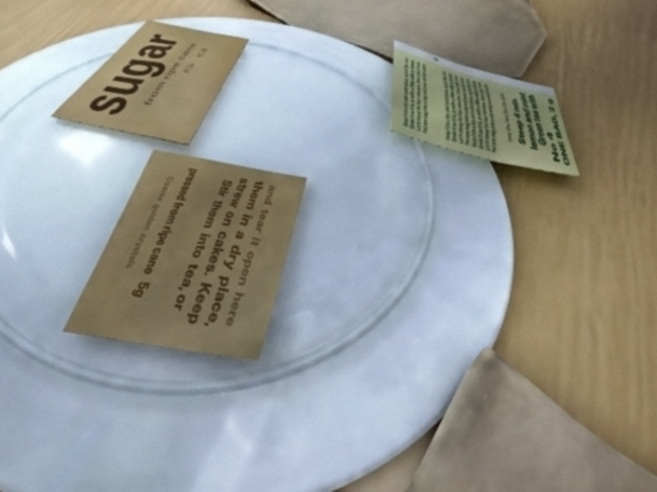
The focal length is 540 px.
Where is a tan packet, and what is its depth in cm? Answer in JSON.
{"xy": [164, 290], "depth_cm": 12.7}
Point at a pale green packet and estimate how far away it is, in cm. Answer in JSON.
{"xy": [423, 104], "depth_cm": 18.2}
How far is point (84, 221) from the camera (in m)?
0.145
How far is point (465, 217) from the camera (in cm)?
15.8
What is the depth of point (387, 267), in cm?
14.2
